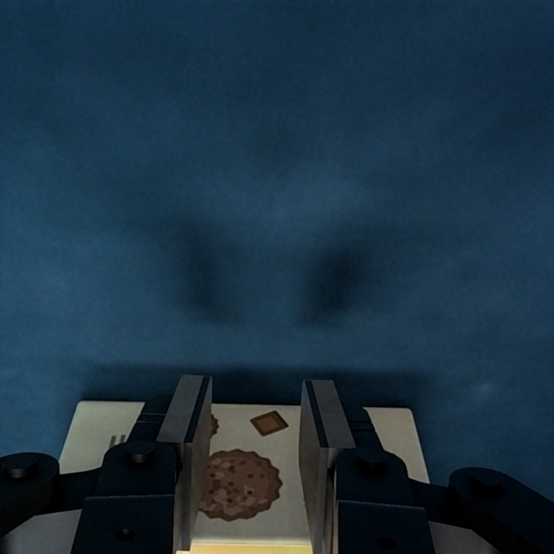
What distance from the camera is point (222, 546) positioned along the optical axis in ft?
0.528

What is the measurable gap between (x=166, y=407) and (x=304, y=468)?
3.3cm

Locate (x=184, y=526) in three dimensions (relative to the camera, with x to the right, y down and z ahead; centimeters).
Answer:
(-1.7, 4.6, 12.4)

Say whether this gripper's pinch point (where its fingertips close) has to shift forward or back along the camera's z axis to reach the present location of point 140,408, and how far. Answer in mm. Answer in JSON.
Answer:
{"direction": "forward", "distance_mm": 44}

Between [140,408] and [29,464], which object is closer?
[29,464]

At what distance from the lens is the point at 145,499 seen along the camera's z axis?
91 millimetres

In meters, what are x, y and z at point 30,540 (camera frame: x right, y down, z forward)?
(-0.038, 0.041, 0.103)

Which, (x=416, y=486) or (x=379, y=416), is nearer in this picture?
(x=416, y=486)

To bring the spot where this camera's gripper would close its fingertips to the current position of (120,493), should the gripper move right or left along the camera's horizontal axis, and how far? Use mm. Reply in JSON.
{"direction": "left", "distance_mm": 19}

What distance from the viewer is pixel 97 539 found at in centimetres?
8.1

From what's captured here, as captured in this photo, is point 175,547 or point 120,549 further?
point 175,547

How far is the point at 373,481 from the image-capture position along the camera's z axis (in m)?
0.108

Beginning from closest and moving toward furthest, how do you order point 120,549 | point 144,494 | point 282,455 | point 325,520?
point 120,549 → point 144,494 → point 325,520 → point 282,455

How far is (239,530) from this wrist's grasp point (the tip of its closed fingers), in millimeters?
29

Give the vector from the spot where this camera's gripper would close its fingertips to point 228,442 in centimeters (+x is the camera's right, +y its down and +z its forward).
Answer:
(-0.9, 1.2, 3.4)

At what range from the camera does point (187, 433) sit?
0.405ft

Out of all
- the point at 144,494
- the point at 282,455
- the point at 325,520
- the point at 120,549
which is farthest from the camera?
the point at 282,455

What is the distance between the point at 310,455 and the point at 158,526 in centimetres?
5.6

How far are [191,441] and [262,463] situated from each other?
64mm

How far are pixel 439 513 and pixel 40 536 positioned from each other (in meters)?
0.064

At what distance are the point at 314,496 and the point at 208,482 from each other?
0.054m

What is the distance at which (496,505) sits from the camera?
0.103m

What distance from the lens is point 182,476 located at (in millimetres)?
121

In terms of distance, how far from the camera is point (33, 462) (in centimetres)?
10.6

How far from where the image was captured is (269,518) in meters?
0.166

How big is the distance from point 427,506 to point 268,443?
0.266 ft

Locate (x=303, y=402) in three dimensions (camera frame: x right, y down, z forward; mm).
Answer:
(6, 29, 153)
